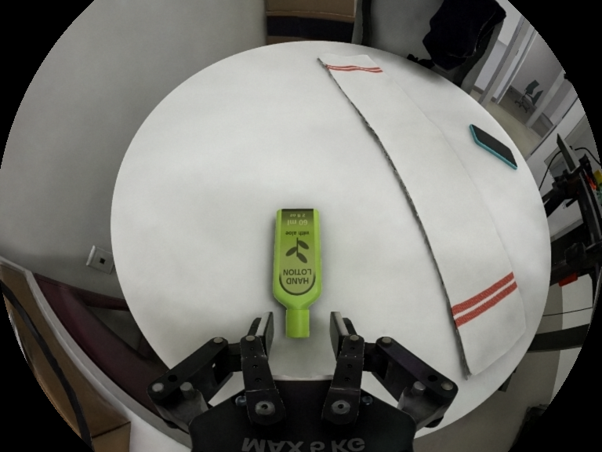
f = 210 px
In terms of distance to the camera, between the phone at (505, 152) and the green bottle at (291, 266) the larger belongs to the phone.
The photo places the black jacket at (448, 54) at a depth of 31.7 cm.
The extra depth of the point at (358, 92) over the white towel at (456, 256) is 13.3 cm.
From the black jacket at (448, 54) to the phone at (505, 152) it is 28.9 cm.
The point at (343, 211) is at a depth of 22.4 cm.
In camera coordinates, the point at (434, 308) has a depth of 17.9 cm.
